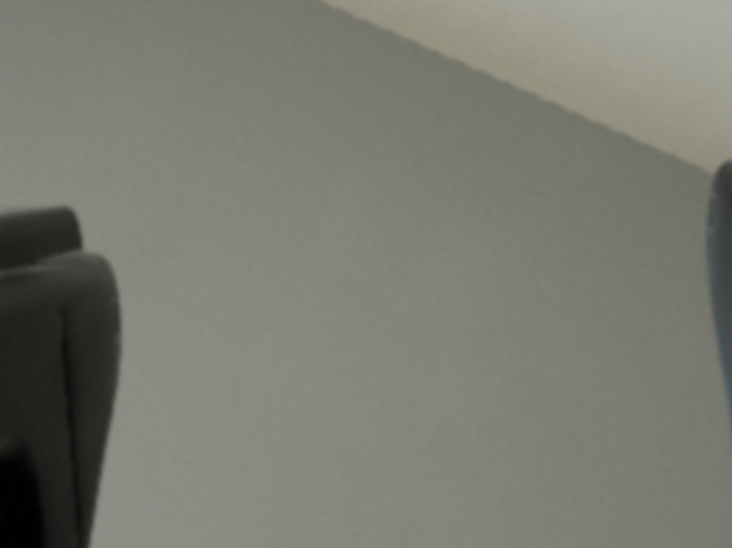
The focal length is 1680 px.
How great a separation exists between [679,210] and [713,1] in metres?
0.416

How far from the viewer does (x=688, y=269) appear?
1345 millimetres

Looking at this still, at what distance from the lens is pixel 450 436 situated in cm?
132.6

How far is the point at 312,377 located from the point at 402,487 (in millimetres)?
111

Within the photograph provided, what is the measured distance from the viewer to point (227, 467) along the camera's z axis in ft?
4.320

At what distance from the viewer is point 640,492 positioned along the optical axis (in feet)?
4.363

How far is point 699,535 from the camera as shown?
1330 millimetres

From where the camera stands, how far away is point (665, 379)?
1.338 m

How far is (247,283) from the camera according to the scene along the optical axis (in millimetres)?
1328

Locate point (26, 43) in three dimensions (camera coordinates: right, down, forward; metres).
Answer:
(-0.269, -0.183, 1.335)

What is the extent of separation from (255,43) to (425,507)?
390 millimetres

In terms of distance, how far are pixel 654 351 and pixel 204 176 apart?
1.257 feet

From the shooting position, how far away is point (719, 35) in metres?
1.005

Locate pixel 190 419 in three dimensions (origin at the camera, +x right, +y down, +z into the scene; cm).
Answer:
(-13.5, 11.2, 131.8)

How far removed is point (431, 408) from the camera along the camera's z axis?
132.7 centimetres

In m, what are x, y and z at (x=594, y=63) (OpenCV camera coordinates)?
(0.163, -0.150, 1.184)

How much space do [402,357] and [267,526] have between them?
0.546ft
